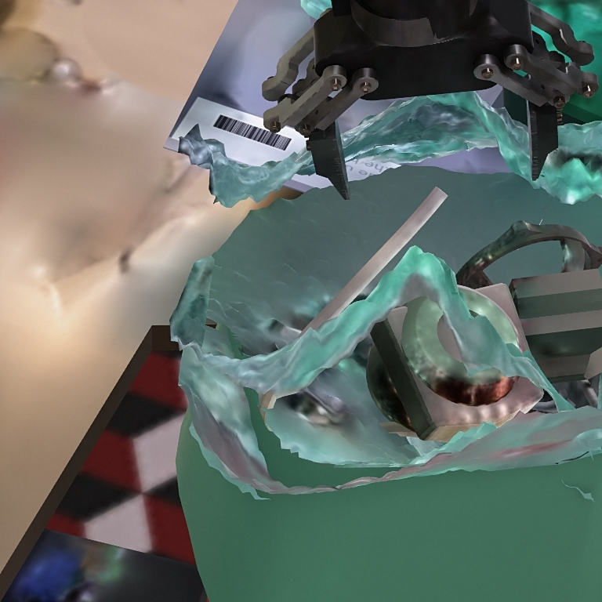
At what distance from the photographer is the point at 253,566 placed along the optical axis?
40.86 inches

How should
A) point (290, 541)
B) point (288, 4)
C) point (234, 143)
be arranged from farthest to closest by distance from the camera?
point (288, 4) > point (234, 143) > point (290, 541)

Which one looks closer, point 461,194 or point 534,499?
point 534,499

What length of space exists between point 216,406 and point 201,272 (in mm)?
69

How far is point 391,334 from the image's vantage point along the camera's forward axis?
1.04 metres

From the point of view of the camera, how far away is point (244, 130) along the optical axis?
131.7cm

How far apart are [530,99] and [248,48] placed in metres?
0.51

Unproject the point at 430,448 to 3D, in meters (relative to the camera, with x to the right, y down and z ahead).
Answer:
(0.069, 0.079, 1.079)

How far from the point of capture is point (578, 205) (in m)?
1.16

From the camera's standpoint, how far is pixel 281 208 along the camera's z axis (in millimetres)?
1166

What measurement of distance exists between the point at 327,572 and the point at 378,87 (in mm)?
273

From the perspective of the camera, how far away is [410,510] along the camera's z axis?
1.02 metres

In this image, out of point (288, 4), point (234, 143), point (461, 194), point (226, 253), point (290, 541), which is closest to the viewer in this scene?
point (290, 541)

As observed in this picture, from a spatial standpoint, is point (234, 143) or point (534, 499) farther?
point (234, 143)

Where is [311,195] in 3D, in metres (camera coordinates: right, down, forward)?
(0.006, -0.062, 1.185)

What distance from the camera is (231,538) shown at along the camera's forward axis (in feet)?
3.44

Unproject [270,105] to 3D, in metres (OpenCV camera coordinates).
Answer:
(-0.020, -0.128, 1.332)

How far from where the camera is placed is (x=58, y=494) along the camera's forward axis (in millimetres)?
1152

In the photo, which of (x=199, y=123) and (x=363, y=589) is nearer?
(x=363, y=589)

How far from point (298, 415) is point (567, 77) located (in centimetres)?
25.4

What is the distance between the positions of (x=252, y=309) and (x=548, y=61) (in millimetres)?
267

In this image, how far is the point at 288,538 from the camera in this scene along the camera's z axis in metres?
1.02

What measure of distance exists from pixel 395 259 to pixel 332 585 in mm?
226
